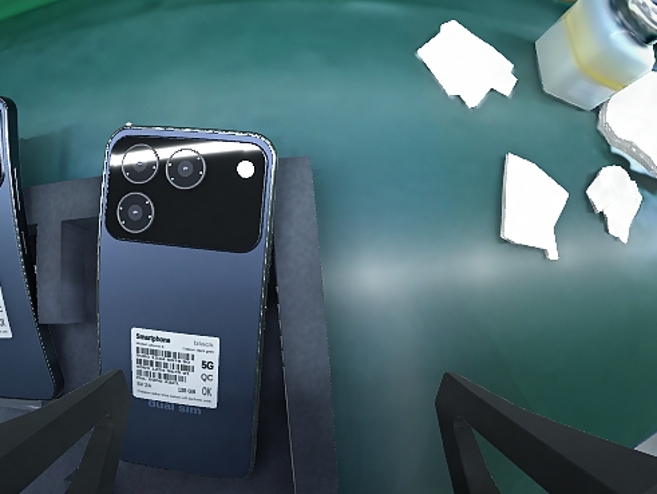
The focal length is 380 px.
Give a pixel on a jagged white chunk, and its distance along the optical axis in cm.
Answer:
[614, 197], 22.2 cm

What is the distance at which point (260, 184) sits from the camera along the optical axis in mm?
148

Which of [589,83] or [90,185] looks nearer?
[90,185]

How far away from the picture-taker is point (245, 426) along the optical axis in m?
0.156

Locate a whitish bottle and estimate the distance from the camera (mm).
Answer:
(630,22), 148 mm

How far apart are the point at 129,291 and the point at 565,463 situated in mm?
160

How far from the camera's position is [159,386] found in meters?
0.149

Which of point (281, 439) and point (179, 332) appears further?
point (281, 439)

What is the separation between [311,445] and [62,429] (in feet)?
0.361

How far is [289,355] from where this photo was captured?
0.501 ft

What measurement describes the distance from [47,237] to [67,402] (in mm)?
110

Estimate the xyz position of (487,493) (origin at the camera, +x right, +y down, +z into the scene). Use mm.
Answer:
(46, 69, 85)

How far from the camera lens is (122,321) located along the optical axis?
0.145 meters

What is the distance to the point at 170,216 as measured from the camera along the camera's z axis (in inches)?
5.66

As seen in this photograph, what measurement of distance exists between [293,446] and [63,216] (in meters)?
0.149

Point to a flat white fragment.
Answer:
(534, 210)

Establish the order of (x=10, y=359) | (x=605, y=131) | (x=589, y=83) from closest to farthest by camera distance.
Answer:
(x=10, y=359), (x=589, y=83), (x=605, y=131)

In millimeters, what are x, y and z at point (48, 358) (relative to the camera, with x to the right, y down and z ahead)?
(-137, 57, 145)

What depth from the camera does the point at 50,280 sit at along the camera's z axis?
0.462 feet

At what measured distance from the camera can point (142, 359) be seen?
0.147m
